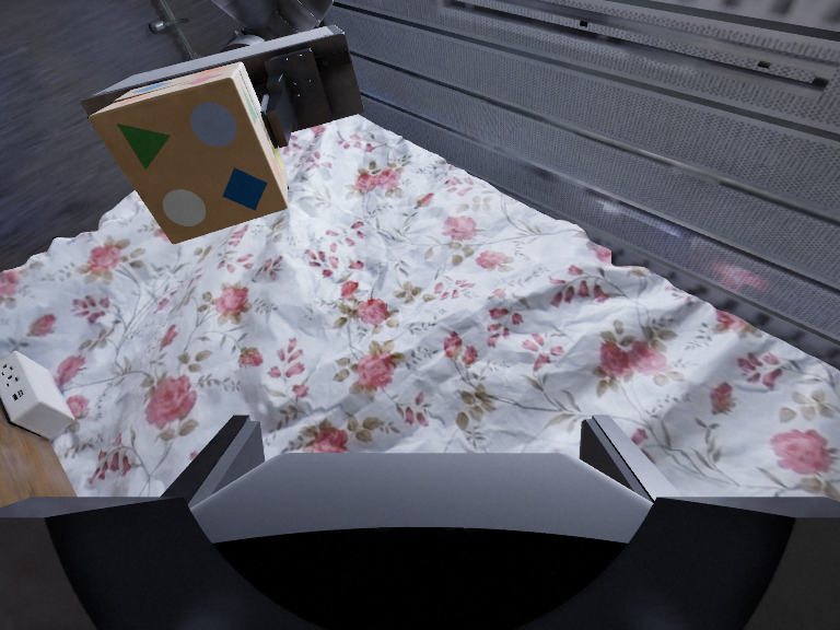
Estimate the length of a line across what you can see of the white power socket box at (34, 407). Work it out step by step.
Actual size ≈ 15.2 cm
Edge pixels: (6, 356), (50, 437)
Apparent size = √((50 - 6)² + (437 - 356)²) = 92 px
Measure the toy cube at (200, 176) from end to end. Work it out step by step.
Actual size ≈ 5.9 cm
Edge pixels: (162, 82), (222, 229)
Apparent size = √((222 - 162)² + (229 - 82)²) = 159 px
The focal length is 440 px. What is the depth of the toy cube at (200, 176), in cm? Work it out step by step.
Distance = focal length × actual size / apparent size = 440 × 5.9 / 159 = 16.3 cm
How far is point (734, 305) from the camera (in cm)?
149.0
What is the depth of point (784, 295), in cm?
134.2
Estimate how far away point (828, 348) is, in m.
1.356
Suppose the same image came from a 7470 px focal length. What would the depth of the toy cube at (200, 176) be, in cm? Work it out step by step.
Distance = focal length × actual size / apparent size = 7470 × 5.9 / 159 = 277.2 cm
